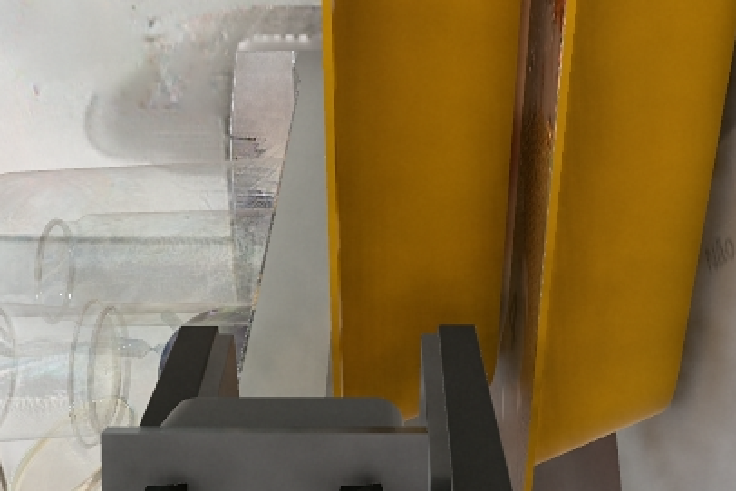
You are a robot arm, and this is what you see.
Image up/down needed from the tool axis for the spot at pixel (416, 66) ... up
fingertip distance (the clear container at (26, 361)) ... 300 millimeters
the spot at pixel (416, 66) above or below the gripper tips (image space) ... above
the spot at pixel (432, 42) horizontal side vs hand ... right
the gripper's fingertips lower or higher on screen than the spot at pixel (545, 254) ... lower
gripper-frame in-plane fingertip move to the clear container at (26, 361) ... 157 millimeters to the left, then 149 millimeters down
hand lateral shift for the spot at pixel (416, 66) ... 16 millimeters to the right
